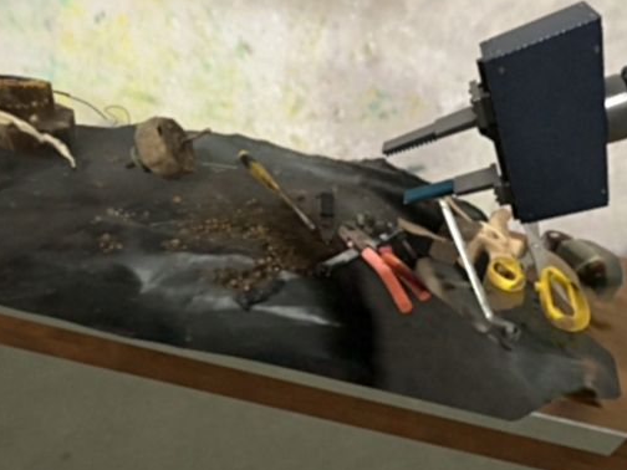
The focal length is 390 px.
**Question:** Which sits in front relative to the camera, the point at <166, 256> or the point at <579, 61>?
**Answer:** Closer: the point at <579, 61>

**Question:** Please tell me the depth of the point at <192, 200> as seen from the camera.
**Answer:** Maybe 58.5 cm.

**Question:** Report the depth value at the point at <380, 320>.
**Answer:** 42.4 cm.

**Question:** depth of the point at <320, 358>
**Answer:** I'd say 37.0 cm.

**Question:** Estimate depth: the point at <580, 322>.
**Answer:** Estimated at 38.6 cm.

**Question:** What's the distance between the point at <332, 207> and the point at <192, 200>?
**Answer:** 20.5 cm or so.

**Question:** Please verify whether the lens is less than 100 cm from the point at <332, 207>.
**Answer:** Yes

